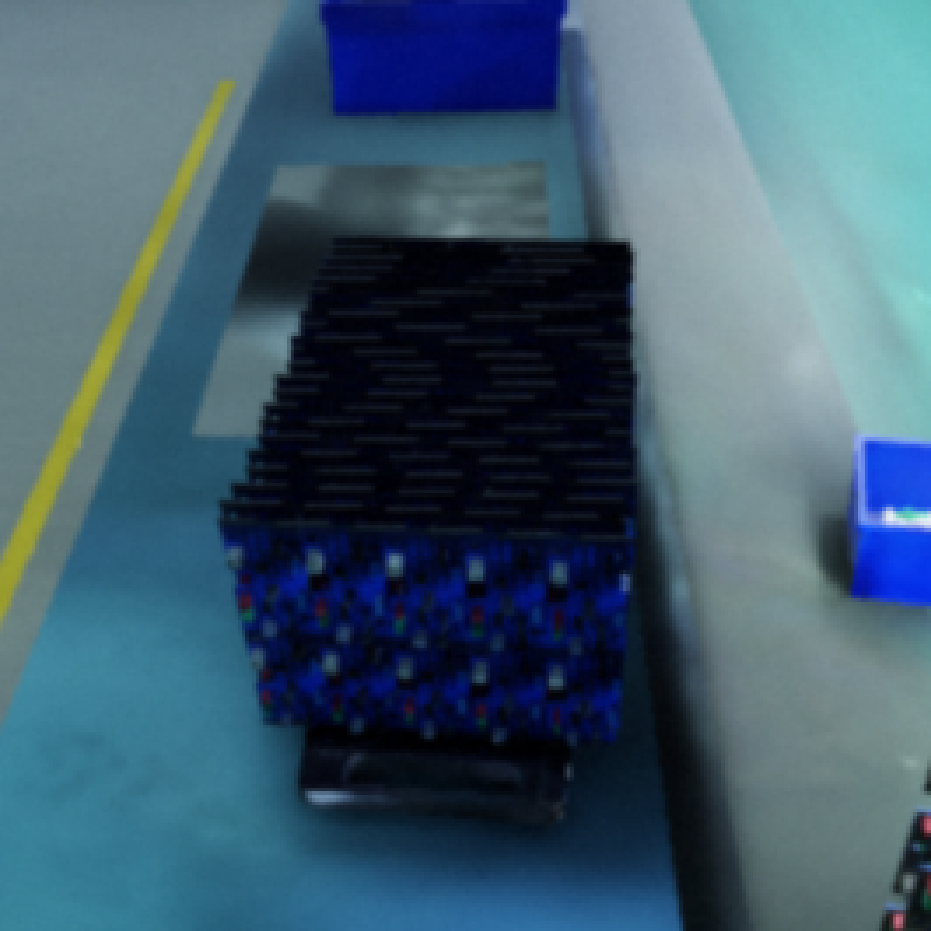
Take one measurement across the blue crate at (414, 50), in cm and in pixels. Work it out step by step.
Actual span ≈ 27.6 cm
Edges: (319, 19), (566, 13)
Apparent span = √((566 − 319)² + (19 − 13)²) = 247 px
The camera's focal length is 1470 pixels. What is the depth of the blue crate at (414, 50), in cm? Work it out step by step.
Distance = focal length × actual span ÷ apparent span = 1470 × 27.6 ÷ 247 = 164.3 cm
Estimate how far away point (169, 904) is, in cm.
75.8
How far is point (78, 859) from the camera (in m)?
0.787
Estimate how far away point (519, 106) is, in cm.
170.6
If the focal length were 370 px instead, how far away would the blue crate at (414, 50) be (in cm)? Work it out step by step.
Distance = focal length × actual span ÷ apparent span = 370 × 27.6 ÷ 247 = 41.3 cm
